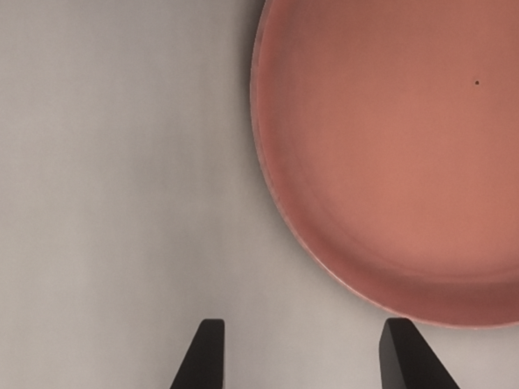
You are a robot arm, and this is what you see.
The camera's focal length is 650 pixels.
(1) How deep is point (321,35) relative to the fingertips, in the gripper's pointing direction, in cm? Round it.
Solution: Approx. 17 cm
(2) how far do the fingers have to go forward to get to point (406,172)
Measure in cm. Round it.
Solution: Approx. 14 cm
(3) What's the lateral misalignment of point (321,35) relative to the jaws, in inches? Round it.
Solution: Right by 1 in
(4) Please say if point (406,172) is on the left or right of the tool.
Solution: Right
